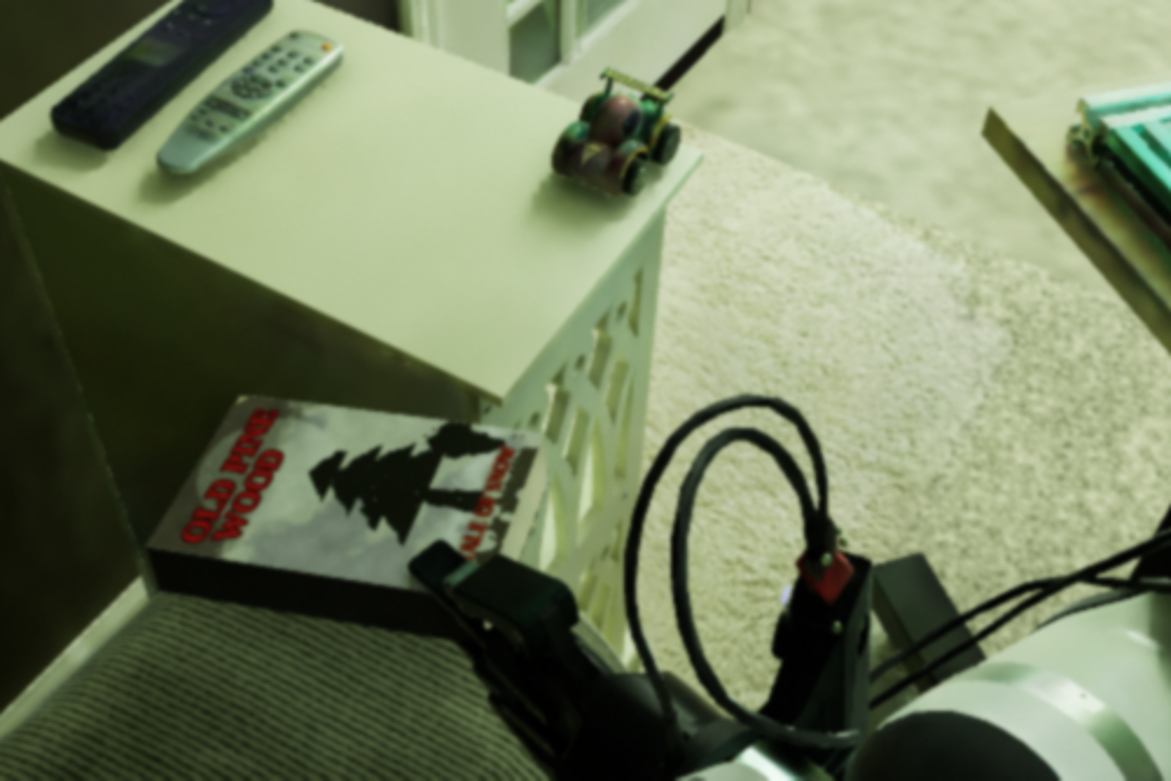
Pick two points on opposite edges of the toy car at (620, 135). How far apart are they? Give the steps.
Real size ~ 6.7 cm
Endpoints: (579, 119), (673, 156)
Size in pixels = sqrt((673 - 579)**2 + (156 - 119)**2) = 101 px
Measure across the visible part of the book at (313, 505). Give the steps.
Real size ~ 17.4 cm
Endpoints: (184, 484), (525, 542)
Size in pixels = sqrt((525 - 184)**2 + (542 - 484)**2) = 346 px
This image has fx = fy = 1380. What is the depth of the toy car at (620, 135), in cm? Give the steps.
Distance from the camera = focal length * real size / size in pixels = 1380 * 6.7 / 101 = 91.5 cm
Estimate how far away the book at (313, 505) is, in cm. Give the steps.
Distance from the camera = focal length * real size / size in pixels = 1380 * 17.4 / 346 = 69.4 cm
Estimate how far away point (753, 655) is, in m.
1.51
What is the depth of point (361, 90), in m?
0.98
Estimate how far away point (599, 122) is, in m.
0.89
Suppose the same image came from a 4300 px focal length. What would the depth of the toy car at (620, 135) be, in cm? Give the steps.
Distance from the camera = focal length * real size / size in pixels = 4300 * 6.7 / 101 = 285.2 cm
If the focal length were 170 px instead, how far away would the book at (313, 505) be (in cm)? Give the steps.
Distance from the camera = focal length * real size / size in pixels = 170 * 17.4 / 346 = 8.5 cm
